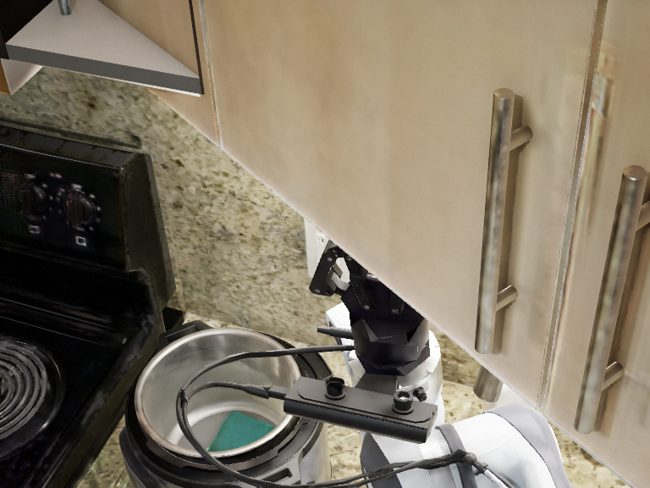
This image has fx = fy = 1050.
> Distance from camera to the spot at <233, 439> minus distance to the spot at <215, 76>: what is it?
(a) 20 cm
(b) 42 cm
b
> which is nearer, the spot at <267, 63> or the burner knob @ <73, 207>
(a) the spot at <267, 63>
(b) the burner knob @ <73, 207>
a
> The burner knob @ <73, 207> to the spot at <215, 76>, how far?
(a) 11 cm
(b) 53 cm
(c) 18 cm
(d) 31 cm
b
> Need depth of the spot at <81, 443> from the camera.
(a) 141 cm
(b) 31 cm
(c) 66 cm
a
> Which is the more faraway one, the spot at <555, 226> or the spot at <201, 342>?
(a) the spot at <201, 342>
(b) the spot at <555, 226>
a
